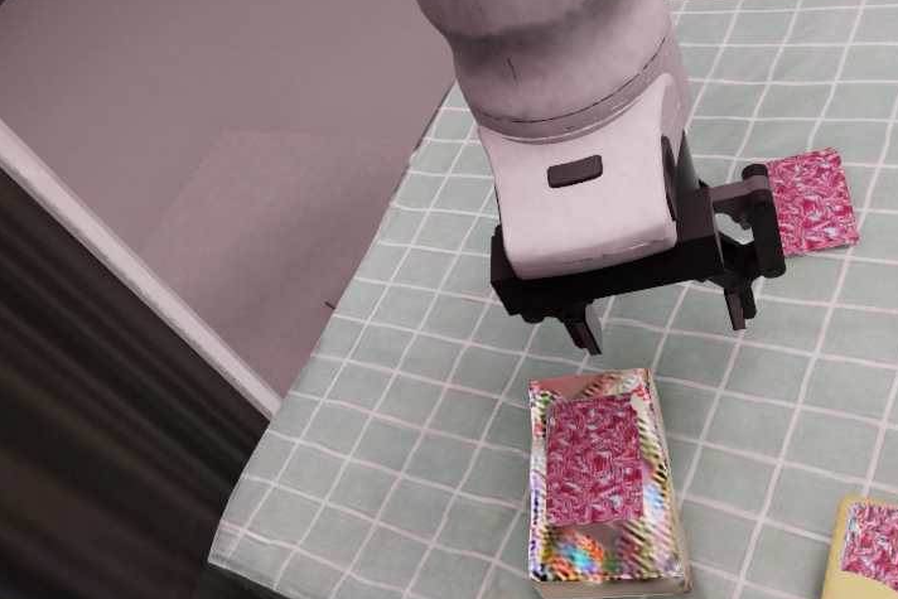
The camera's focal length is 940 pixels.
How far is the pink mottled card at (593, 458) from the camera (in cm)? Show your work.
Real size ≈ 5.6 cm
Endpoints: (546, 462), (640, 456)
Size in the image = √((640 - 546)² + (462 - 456)²) = 94 px
Depth = focal length · real size / size in the image = 940 · 5.6 / 94 = 56.0 cm
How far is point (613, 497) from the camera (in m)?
0.541
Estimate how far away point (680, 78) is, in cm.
37.7
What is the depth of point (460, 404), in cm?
66.3
